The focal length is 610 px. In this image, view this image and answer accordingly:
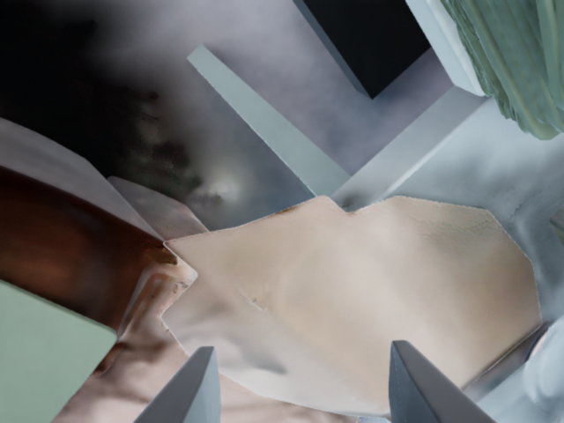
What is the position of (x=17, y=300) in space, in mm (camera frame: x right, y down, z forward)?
(-230, 77, 526)

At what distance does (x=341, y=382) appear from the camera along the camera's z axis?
485mm

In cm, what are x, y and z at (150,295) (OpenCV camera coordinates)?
(-13.9, 8.9, 63.9)

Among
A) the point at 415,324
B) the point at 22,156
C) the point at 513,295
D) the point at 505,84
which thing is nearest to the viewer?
the point at 505,84

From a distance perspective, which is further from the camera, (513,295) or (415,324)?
(513,295)

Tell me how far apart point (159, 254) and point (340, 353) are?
11.16 inches

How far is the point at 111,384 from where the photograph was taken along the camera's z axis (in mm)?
664

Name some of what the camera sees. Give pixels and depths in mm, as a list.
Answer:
- tan sheet (278, 315): 417 mm

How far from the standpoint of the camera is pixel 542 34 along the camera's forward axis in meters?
0.22

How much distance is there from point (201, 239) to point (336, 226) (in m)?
0.10

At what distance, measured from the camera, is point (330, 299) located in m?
0.42

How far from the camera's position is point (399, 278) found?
1.457 feet

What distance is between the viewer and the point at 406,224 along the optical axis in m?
0.42

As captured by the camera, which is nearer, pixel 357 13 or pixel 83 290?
pixel 83 290

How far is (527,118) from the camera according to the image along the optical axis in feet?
1.04

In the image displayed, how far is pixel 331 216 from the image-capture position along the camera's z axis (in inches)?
15.68

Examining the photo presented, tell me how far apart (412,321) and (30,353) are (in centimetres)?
34.6

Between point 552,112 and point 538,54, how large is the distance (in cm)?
3.9
